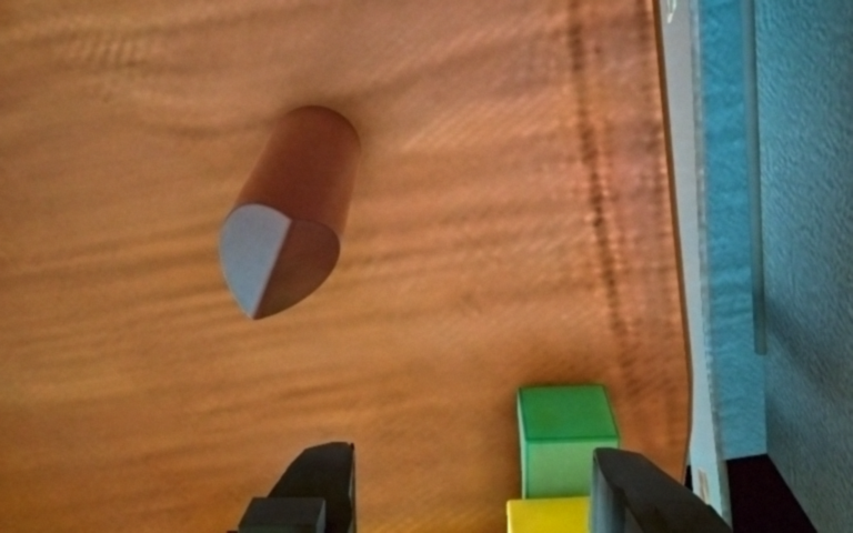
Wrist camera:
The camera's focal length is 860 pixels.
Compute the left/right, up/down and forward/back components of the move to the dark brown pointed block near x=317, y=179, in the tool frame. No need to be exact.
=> Left: 4 centimetres, then up: 7 centimetres, then forward: 2 centimetres
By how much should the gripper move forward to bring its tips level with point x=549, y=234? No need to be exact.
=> Roughly 8 centimetres
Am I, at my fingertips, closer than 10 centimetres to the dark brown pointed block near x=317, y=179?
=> Yes
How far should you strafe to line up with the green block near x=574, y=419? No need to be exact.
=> Right: 4 centimetres
